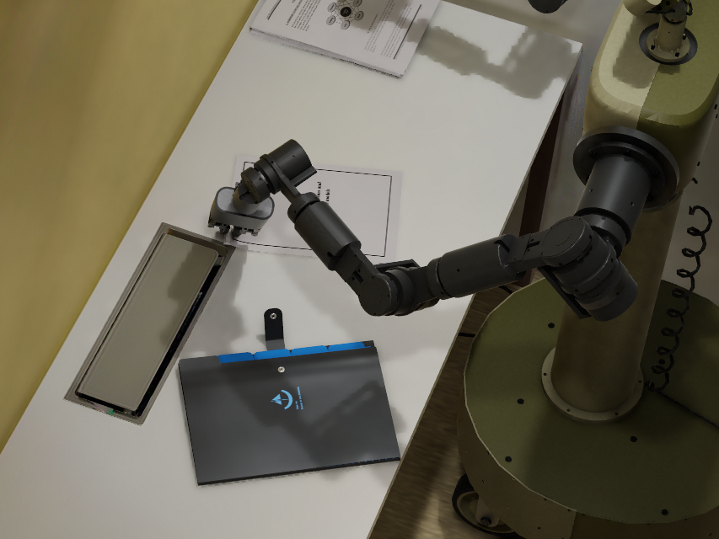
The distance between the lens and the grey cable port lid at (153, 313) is 402 cm.
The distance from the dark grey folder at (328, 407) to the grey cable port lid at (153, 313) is 35 cm.
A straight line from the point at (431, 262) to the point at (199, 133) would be 77 cm long.
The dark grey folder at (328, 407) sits 391 cm from the camera.
